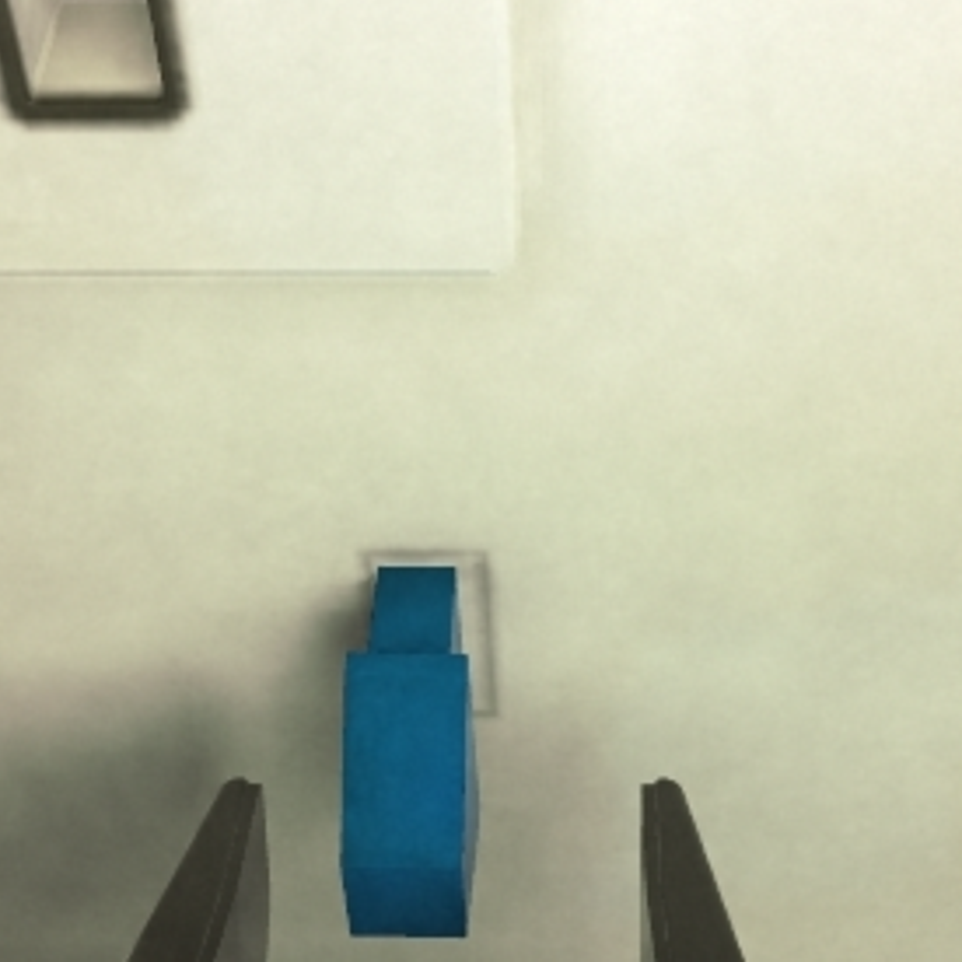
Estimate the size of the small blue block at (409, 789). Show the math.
Physical size ≈ 2.9 cm
Opposite edges: (409, 567), (409, 937)
Apparent size = 937 − 567 = 370 px
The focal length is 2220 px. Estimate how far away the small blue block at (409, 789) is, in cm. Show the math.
Depth = focal length × physical size ÷ apparent size = 2220 × 2.9 ÷ 370 = 17.4 cm
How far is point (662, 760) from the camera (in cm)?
19.7
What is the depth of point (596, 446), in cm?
16.9
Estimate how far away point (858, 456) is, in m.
0.170
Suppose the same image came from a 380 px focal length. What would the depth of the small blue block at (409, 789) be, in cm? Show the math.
Depth = focal length × physical size ÷ apparent size = 380 × 2.9 ÷ 370 = 3.0 cm
